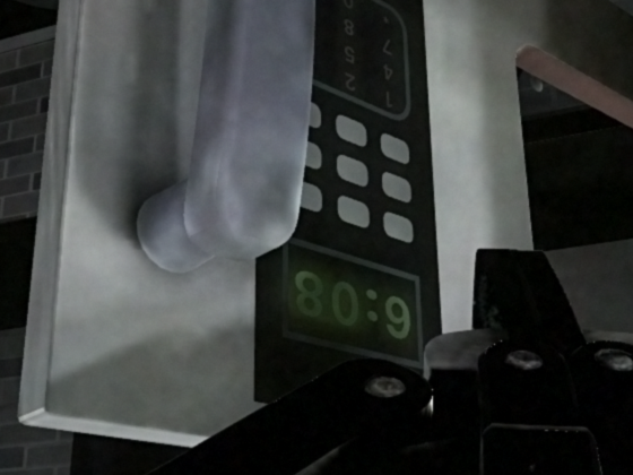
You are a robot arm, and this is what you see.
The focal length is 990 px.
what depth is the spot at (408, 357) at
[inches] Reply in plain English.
The range from the camera to the spot at (408, 357) is 7.6 in.

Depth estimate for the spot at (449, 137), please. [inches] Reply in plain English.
The depth of the spot at (449, 137) is 8.8 in.

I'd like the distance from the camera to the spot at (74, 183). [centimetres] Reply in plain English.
The camera sees the spot at (74, 183) at a depth of 15.6 cm.

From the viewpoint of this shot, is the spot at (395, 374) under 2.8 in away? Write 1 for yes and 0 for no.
0

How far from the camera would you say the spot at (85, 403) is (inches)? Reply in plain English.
The spot at (85, 403) appears at a camera distance of 5.7 in.

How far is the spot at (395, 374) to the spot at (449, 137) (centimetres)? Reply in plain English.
The spot at (395, 374) and the spot at (449, 137) are 11.3 cm apart.

